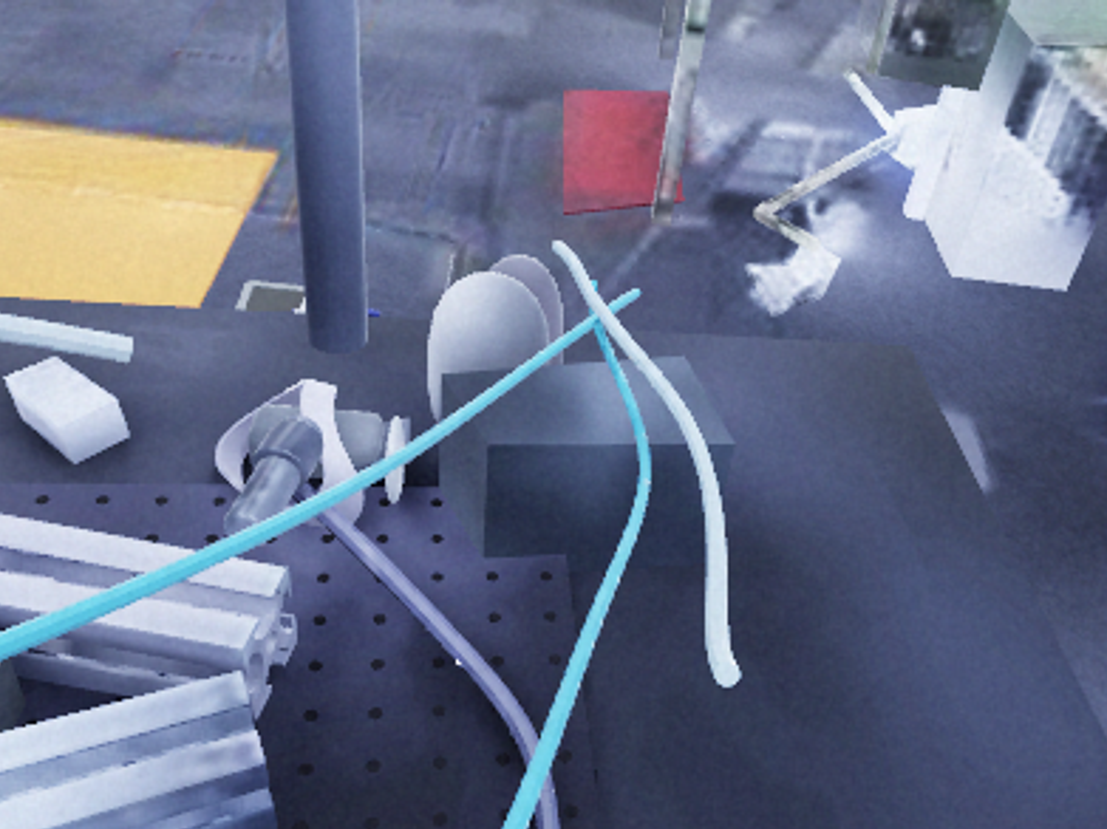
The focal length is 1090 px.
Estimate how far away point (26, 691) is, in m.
0.43
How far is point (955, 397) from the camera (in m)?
2.03
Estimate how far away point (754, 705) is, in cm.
50.5
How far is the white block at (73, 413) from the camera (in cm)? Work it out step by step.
Real size: about 5.6 cm
Opposite edges: (22, 369), (110, 445)
Size in the image = sqrt((110 - 22)^2 + (445 - 369)^2) = 116 px
Depth = focal length * real size / size in the image = 1090 * 5.6 / 116 = 52.6 cm
